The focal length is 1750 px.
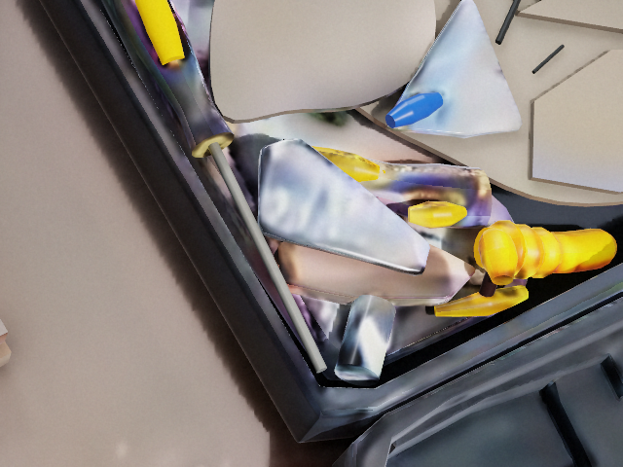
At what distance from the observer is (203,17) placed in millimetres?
704

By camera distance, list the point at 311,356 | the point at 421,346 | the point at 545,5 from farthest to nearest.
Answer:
the point at 545,5 → the point at 421,346 → the point at 311,356

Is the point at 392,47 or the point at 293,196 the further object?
the point at 392,47

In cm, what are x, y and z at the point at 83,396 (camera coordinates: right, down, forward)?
(-8.6, 6.1, 65.6)

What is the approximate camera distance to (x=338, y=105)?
0.684 metres

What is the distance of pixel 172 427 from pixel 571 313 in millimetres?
160

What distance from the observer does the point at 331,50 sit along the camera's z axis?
0.695 metres

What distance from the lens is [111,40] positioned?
2.197ft

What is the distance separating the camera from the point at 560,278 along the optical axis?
0.727m

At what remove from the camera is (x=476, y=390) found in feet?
2.162

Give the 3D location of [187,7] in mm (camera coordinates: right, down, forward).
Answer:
(-50, -91, 704)

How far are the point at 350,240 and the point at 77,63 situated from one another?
0.135 metres

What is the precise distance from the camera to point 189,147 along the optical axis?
668 mm

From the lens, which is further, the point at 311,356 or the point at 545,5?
the point at 545,5

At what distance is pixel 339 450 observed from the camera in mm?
676

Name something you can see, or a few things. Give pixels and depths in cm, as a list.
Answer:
- screwdriver (195, 104): 66.5 cm

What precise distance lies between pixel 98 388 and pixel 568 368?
0.183 metres

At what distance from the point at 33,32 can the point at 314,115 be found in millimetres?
123
